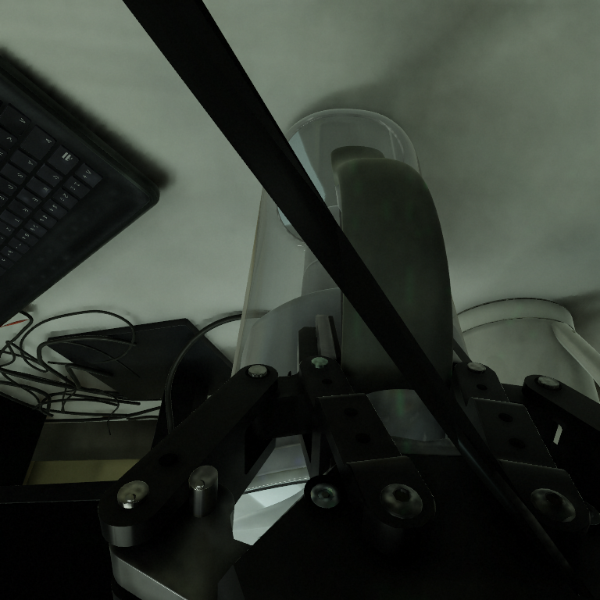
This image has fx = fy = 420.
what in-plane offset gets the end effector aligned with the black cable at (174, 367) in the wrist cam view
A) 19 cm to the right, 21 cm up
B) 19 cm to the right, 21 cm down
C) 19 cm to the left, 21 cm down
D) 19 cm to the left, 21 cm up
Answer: C
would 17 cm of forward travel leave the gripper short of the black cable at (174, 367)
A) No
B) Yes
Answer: B
